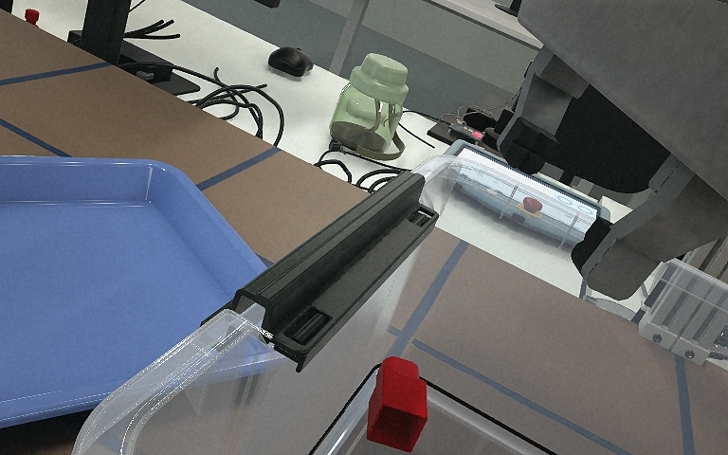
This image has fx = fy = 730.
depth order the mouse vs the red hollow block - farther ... the mouse
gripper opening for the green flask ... 0.103 m
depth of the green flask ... 1.117 m
